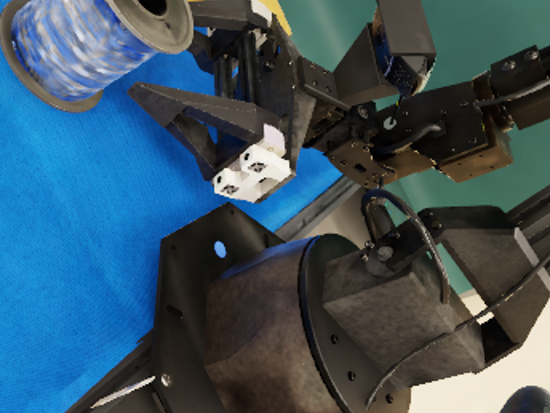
**Question:** Find the depth of the blue spool at (111, 31). (Unit: m)
**Answer:** 0.365 m

**Question:** Find the depth of the spot at pixel (42, 170). (Unit: m)
**Answer:** 0.379 m

**Question:** Find the depth of the spot at pixel (245, 133). (Unit: m)
**Answer:** 0.409 m

**Question:** Find the depth of the spot at pixel (19, 354). (Unit: m)
**Answer:** 0.317 m

**Question:** Find the depth of the spot at pixel (216, 93). (Unit: m)
**Answer:** 0.476 m

